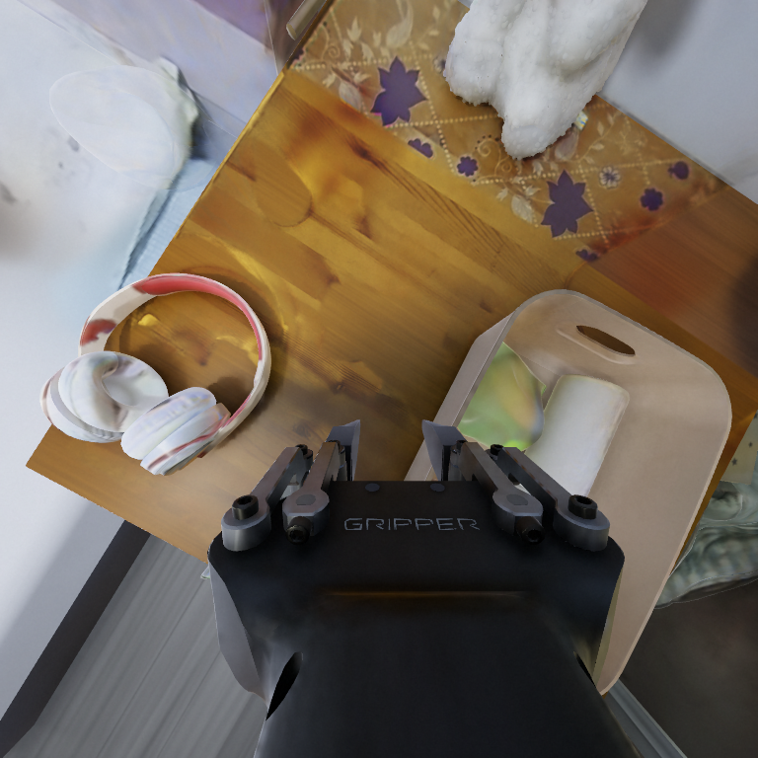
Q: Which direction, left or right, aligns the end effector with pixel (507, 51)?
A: Right, I think.
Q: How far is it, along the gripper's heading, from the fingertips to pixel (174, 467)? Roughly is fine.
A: Close to 5 cm.
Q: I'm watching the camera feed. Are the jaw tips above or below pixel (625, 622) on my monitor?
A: The jaw tips appear above pixel (625, 622) in the picture.
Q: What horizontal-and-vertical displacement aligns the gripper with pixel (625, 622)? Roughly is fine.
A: Move the gripper 19 cm right and 18 cm down.
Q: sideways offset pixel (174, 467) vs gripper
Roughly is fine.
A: 19 cm left to line up with pixel (174, 467).
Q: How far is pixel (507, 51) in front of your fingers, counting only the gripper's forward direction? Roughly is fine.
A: Pixel (507, 51) is 16 cm ahead.
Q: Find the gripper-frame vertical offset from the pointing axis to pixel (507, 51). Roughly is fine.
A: For the arm to point straight at pixel (507, 51), its up/down shift in the tool frame is 35 cm up.
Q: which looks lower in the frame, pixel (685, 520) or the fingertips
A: In the frame, pixel (685, 520) appears lower than the fingertips.
